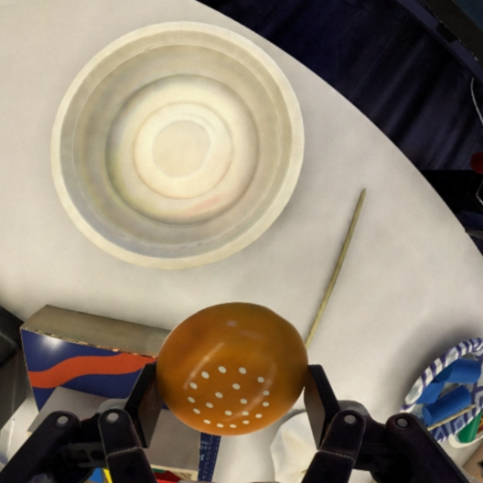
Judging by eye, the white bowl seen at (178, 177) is 8.3 in from the camera.
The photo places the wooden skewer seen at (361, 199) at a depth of 8.8 in.
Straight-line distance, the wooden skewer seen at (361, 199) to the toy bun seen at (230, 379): 7.1 in.
